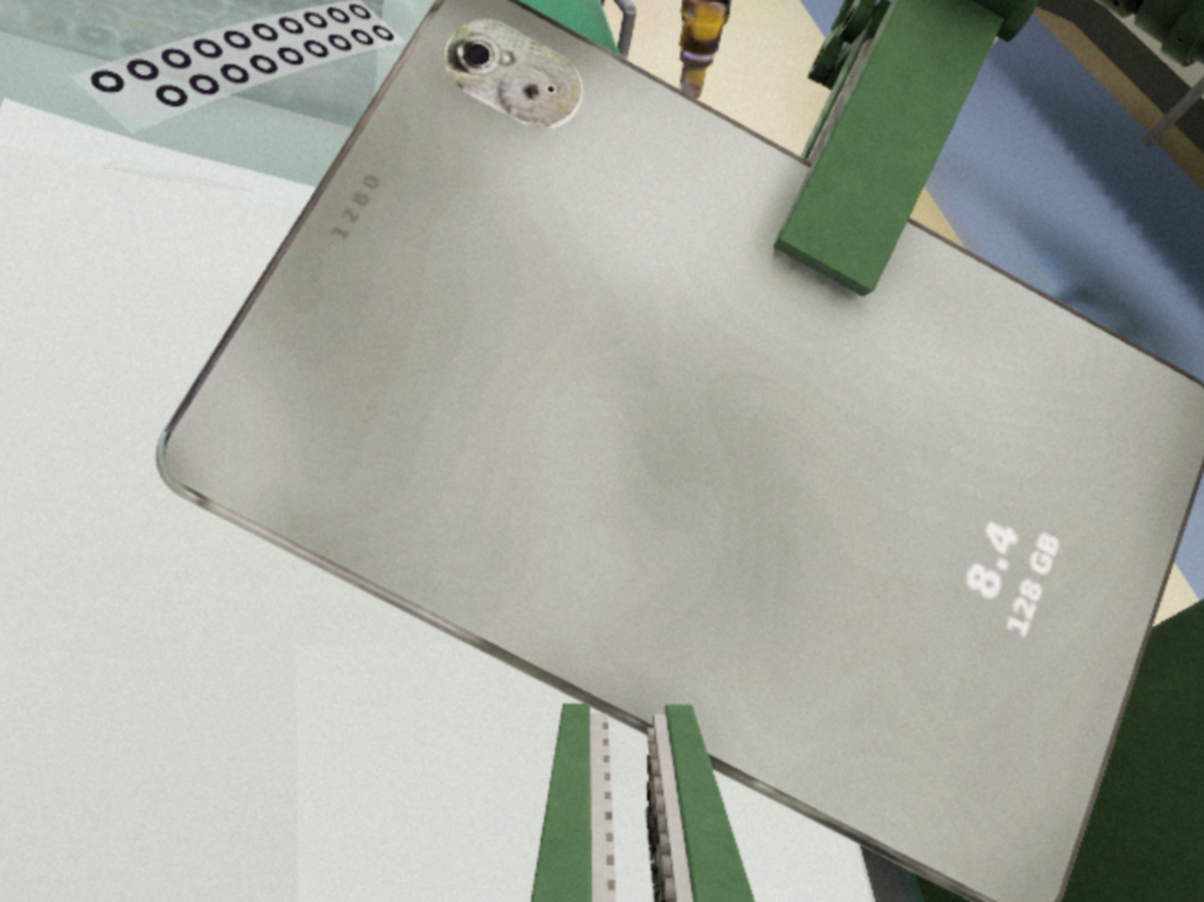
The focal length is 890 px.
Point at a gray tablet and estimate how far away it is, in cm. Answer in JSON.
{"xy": [782, 515], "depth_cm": 18.8}
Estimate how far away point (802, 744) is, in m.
0.180
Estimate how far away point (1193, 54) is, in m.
0.527
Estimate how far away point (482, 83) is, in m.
0.193
